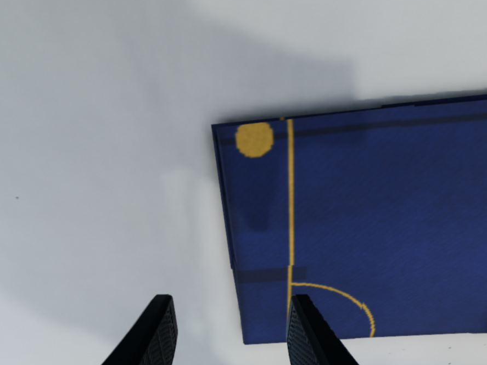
> So if I just push forward from here, do I pass within 4.9 cm of the surface at (184, 324)?
No
> Is the surface at (9, 284) leftward or rightward of the gripper?
Left
> How far ahead of your fingertips is the surface at (9, 284), counting only the way the gripper faces? (in cm)
5.0 cm
> Robot self-check: advance 10 cm in gripper direction; still short of the surface at (184, 324)?
No
